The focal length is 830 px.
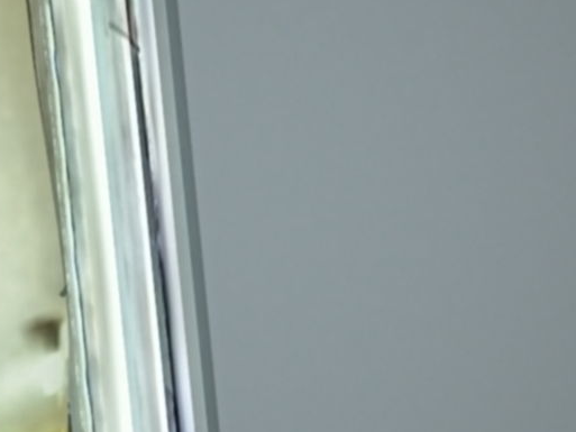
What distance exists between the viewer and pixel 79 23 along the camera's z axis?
2.417 feet

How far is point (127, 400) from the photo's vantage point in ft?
2.519

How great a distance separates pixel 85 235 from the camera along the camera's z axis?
2.403ft

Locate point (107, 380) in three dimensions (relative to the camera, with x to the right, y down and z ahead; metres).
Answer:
(-0.172, 0.149, 0.745)

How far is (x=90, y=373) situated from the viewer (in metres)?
0.736

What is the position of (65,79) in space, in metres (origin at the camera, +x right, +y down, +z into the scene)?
(-0.207, -0.123, 0.724)

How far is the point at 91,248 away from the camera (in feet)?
2.415

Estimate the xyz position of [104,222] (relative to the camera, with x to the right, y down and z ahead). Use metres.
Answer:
(-0.177, 0.006, 0.753)

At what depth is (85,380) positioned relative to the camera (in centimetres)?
74.0

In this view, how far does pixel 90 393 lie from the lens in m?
0.736

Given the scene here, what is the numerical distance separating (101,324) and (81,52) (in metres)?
0.249

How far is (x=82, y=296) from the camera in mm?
734

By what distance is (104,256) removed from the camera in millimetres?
751
